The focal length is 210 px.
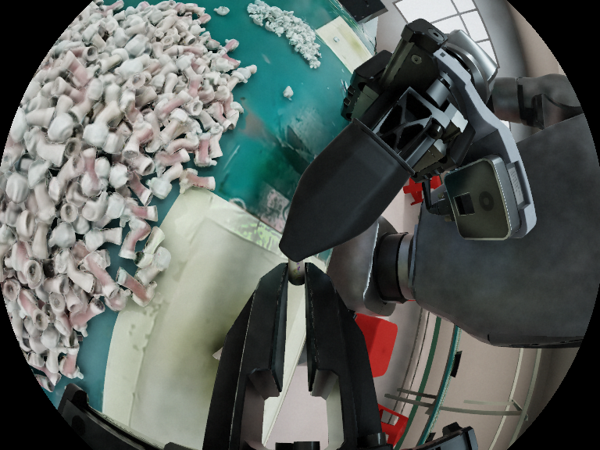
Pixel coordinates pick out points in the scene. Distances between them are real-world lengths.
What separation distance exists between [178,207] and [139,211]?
2.6cm

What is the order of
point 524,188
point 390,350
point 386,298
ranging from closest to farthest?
point 524,188
point 386,298
point 390,350

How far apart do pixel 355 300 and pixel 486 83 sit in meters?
0.238

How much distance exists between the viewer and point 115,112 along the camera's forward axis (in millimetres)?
61

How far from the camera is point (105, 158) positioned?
6.5 centimetres

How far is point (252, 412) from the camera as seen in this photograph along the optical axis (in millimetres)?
37

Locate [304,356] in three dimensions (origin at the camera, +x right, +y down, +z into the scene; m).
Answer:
(0.005, 0.156, 0.217)

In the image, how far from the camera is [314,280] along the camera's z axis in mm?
71

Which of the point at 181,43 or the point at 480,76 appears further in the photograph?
the point at 181,43

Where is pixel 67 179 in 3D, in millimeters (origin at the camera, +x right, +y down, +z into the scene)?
(-96, -19, 47)

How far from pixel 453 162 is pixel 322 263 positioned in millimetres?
142

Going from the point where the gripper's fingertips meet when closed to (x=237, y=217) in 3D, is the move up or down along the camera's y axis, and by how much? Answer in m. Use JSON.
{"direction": "up", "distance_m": 0.023}

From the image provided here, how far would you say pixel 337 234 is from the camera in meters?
0.063

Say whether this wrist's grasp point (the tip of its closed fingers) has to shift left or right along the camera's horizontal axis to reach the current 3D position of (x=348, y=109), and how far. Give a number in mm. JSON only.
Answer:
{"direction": "right", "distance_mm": 27}

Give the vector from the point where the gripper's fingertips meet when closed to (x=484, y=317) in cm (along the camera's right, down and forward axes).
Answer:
(13.7, 4.9, 0.9)

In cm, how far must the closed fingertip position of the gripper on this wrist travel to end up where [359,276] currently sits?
16.2

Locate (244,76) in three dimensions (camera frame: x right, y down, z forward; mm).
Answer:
(-45, -119, 136)

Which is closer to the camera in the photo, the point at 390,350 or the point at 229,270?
the point at 229,270

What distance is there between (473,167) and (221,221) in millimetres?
147

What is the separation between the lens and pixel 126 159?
0.079 meters

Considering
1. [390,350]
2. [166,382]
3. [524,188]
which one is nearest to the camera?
[524,188]

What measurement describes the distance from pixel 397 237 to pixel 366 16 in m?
0.731

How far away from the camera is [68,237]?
2.06 inches

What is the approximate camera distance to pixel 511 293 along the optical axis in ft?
0.282

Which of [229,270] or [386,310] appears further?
[386,310]

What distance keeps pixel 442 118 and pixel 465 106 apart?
0.026 metres

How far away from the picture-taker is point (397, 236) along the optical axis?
9.53 inches
